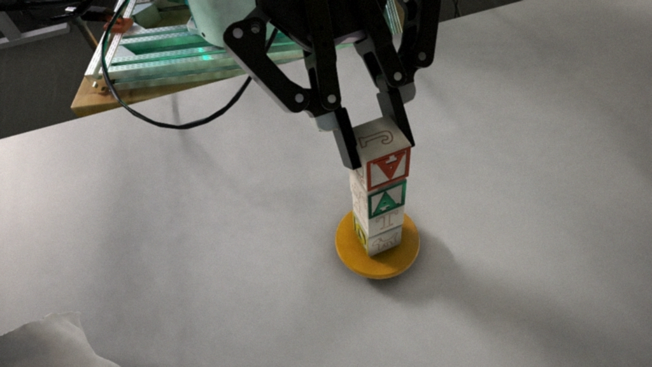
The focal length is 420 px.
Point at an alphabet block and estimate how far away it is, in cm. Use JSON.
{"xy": [374, 136], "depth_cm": 25.3}
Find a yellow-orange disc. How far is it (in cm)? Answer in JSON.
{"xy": [354, 252], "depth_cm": 35.2}
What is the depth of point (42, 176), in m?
0.472
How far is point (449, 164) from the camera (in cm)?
42.5
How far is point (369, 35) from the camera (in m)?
0.238
